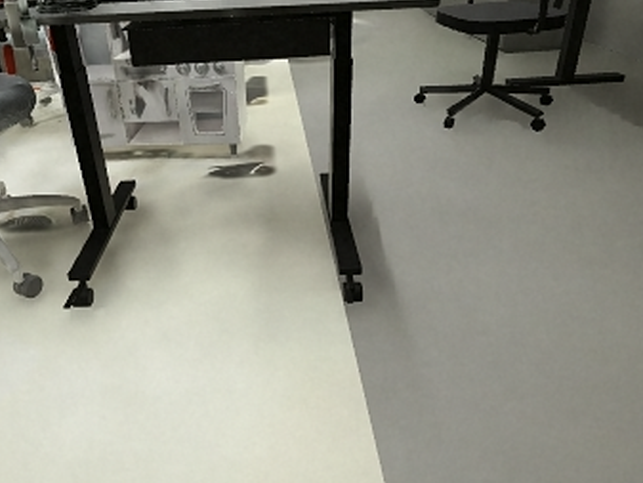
Not the pixel distance, the real one: how far is the spot at <90, 186> from the spot at <340, 407>? Use a full sentence.

The spot at <90, 186> and the spot at <340, 407> sit about 90.3 centimetres from each other.

hey which is further back, the spot at <90, 186> or the spot at <426, 128>
Use a full sentence.

In terms of distance to the camera, between the spot at <90, 186> and the spot at <426, 128> the larger belongs to the spot at <426, 128>.

The toy kitchen at pixel <220, 123> — depth? Use a full sentence.

From where the picture was taken, the toy kitchen at pixel <220, 123> is about 200.0 centimetres away.

Judge whether the spot at <353, 420> lies more than 66 centimetres away from the camera. (yes/no)

Yes

Estimate the distance between the camera and the spot at <0, 474>. Use a full sentence.

The spot at <0, 474> lies at roughly 94.0 centimetres from the camera.

